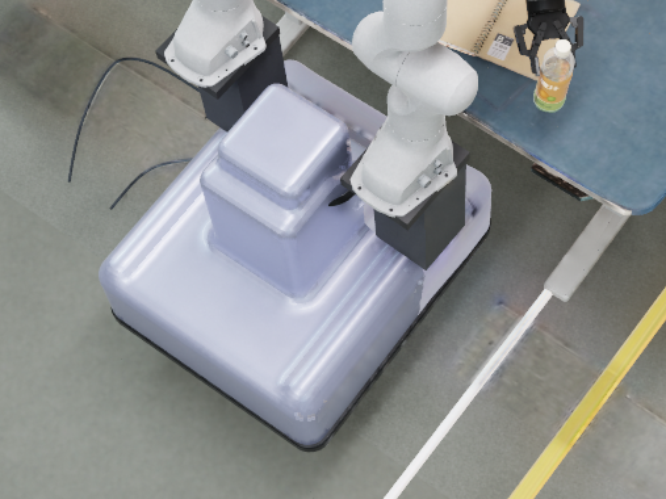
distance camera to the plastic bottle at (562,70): 3.02 m
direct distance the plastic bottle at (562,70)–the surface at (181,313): 1.02 m
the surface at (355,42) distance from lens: 2.89 m
